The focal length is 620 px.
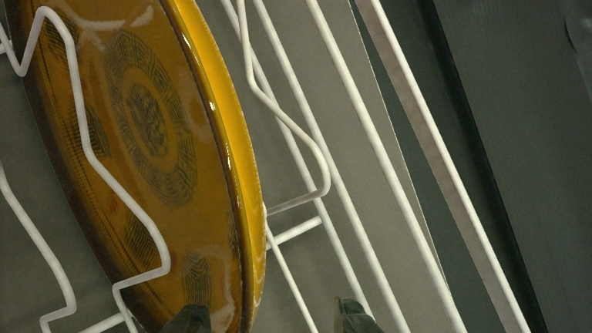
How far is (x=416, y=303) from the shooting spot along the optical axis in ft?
0.892

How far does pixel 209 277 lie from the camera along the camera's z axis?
7.44 inches

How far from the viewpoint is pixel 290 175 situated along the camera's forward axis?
267mm

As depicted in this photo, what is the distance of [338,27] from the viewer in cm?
27.7

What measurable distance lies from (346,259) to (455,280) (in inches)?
2.84

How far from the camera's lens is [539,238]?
285 millimetres

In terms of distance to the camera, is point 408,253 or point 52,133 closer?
point 52,133

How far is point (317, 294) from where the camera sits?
26.4 centimetres

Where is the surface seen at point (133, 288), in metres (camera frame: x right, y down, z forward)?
(-0.060, 0.045, 0.227)

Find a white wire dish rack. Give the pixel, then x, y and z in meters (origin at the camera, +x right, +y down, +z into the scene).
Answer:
(287, 70), at (-0.003, -0.033, 0.215)

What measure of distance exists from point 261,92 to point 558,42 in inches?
6.85

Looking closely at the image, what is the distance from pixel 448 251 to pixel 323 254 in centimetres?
6.4

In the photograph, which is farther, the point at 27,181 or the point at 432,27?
the point at 432,27

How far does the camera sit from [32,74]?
0.231 metres

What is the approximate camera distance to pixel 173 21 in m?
0.119

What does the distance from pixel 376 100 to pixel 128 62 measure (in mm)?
127

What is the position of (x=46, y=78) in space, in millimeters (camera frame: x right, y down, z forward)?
(-94, -33, 232)

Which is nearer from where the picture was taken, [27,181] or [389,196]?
[27,181]
